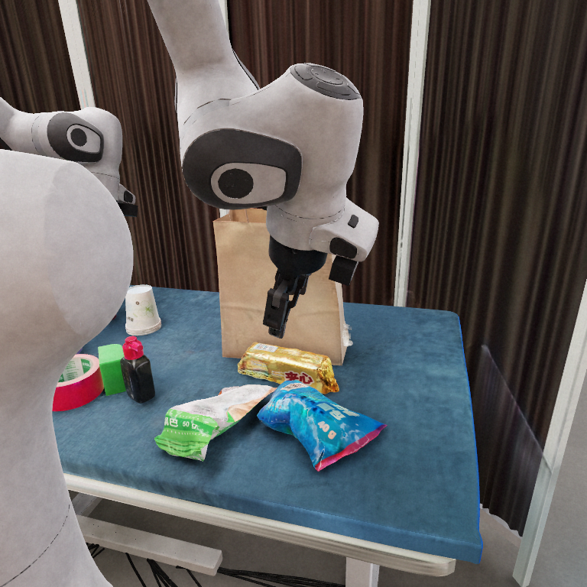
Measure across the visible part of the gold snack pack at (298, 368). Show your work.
Physical span ≈ 15.9 cm
Endpoints: (242, 356), (333, 376)
Span in pixels = √((333 − 242)² + (376 − 356)²) = 93 px
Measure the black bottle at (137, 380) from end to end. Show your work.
Physical span ≈ 7.4 cm
Endpoints: (134, 359), (142, 403)
Span in pixels = √((142 − 134)² + (403 − 359)²) = 45 px
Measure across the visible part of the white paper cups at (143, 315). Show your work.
Physical span ≈ 10.7 cm
Endpoints: (143, 285), (143, 334)
Span in pixels = 334 − 285 = 49 px
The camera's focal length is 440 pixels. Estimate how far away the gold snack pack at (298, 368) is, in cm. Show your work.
Depth = focal length × physical span / span in pixels = 440 × 15.9 / 93 = 75.2 cm
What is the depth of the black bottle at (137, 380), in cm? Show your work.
Depth = focal length × physical span / span in pixels = 440 × 7.4 / 45 = 72.4 cm
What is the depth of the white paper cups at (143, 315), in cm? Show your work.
Depth = focal length × physical span / span in pixels = 440 × 10.7 / 49 = 96.1 cm
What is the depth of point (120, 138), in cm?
92.2
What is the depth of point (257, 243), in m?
0.732
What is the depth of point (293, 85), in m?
0.385
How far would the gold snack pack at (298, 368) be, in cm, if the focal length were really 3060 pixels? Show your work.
Depth = focal length × physical span / span in pixels = 3060 × 15.9 / 93 = 523.2 cm
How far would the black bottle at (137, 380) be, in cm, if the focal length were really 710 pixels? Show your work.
Depth = focal length × physical span / span in pixels = 710 × 7.4 / 45 = 116.8 cm
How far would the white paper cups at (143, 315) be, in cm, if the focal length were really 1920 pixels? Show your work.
Depth = focal length × physical span / span in pixels = 1920 × 10.7 / 49 = 419.3 cm
